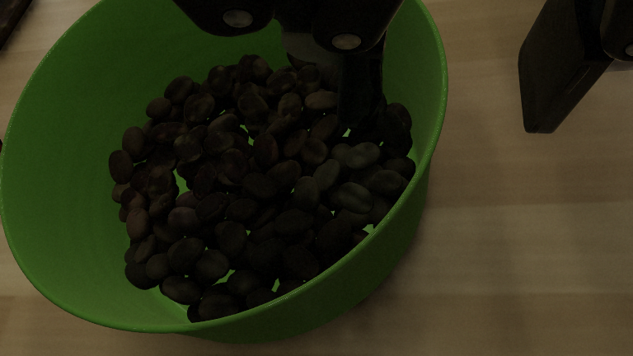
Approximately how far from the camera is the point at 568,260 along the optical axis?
0.605 ft

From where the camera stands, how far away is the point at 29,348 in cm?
21.6

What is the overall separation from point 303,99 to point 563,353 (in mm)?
101

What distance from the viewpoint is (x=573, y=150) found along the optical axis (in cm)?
20.0

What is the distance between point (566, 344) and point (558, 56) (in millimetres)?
73

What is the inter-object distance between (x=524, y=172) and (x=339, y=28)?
103 mm

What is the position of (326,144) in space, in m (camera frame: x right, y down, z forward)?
(0.003, -0.010, 0.204)

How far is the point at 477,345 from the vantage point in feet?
0.589

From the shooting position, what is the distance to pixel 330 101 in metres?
0.208

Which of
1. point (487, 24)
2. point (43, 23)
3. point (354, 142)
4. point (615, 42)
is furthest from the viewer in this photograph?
point (43, 23)

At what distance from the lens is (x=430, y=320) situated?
0.186 meters

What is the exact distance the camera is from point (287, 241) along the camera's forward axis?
197 mm

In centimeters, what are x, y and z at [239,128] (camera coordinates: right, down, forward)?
(-2.4, -1.5, 22.4)

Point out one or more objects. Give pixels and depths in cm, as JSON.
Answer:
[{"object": "dark brown bean", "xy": [210, 259], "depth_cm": 19.2}]

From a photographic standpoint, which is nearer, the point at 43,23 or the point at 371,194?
the point at 371,194

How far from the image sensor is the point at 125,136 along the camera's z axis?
0.223 metres

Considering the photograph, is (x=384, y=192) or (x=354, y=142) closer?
(x=384, y=192)

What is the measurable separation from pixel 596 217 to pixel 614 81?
0.045 meters
